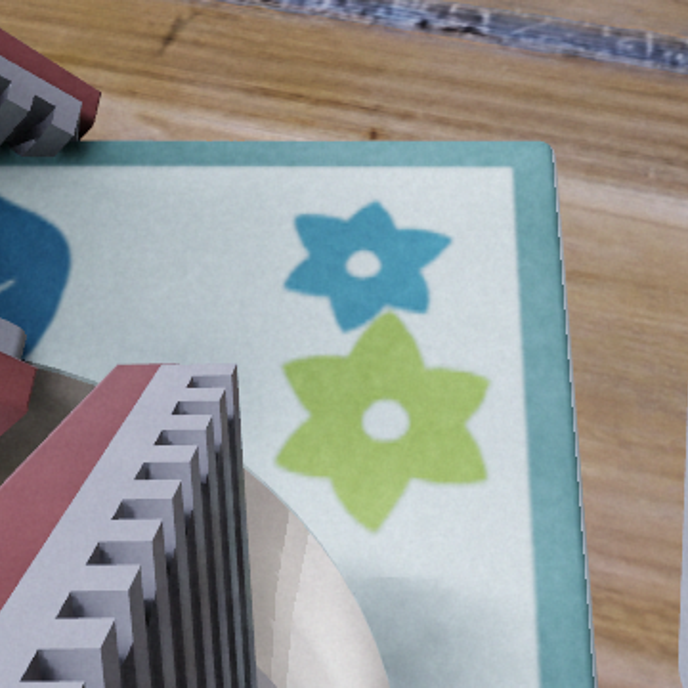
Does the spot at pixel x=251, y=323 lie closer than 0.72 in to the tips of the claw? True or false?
False

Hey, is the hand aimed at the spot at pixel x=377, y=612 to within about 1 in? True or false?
True

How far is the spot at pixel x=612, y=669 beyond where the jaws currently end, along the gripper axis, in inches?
11 in

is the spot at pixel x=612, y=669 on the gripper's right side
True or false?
True

